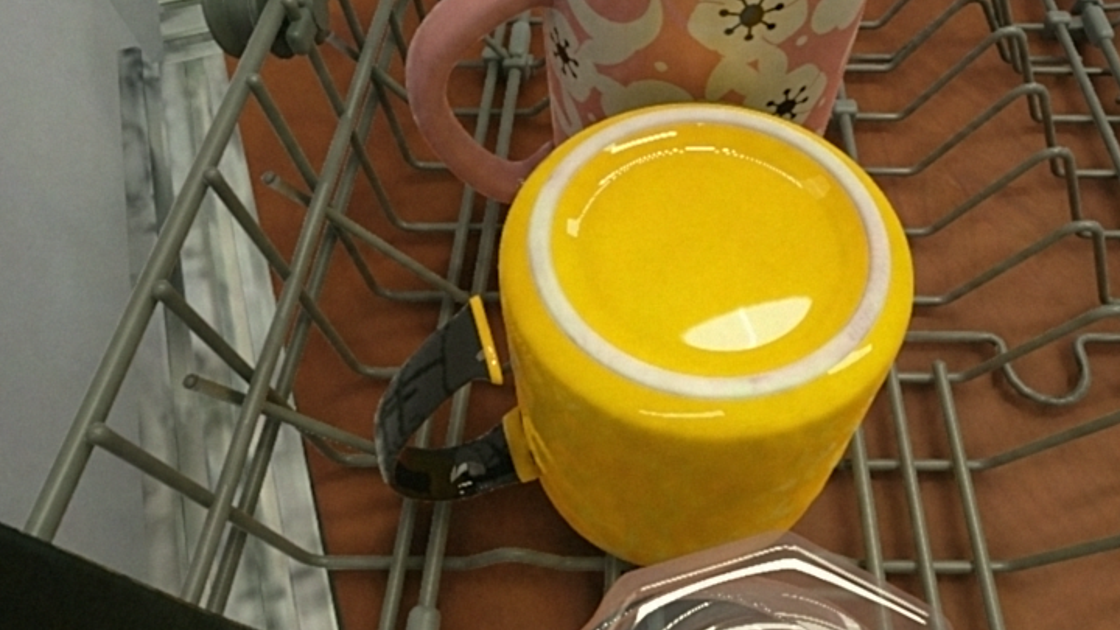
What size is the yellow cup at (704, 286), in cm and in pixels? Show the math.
Actual size ≈ 10.5 cm
Opposite edges: (557, 509), (808, 131)
Size in pixels = sqrt((808 - 557)^2 + (509 - 131)^2) = 454 px
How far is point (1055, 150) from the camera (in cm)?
22.4
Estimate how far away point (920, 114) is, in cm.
29.9
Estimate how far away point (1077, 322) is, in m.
0.199
